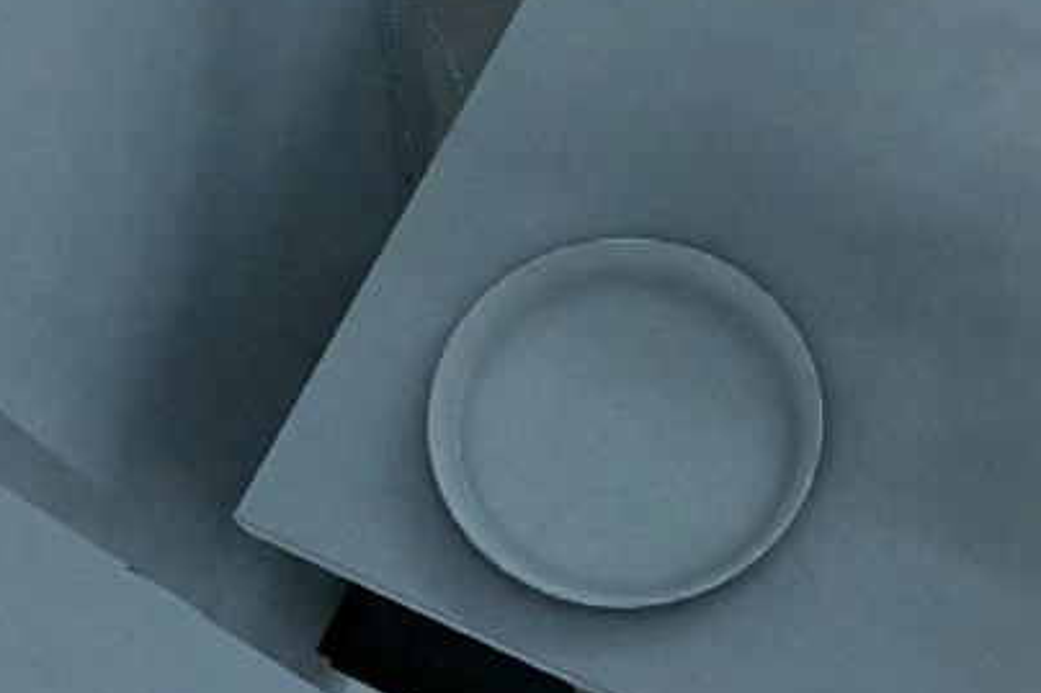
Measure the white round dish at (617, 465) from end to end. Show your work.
Real span ≈ 18.6 cm
Endpoints: (427, 423), (821, 423)
Apparent span = 821 - 427 = 394 px
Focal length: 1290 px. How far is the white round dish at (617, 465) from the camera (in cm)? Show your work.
Depth = focal length × real span / apparent span = 1290 × 18.6 / 394 = 60.9 cm
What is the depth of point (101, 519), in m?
0.81
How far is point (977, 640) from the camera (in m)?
0.58
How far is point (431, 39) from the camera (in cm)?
115.9
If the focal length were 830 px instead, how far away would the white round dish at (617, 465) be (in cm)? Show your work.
Depth = focal length × real span / apparent span = 830 × 18.6 / 394 = 39.2 cm
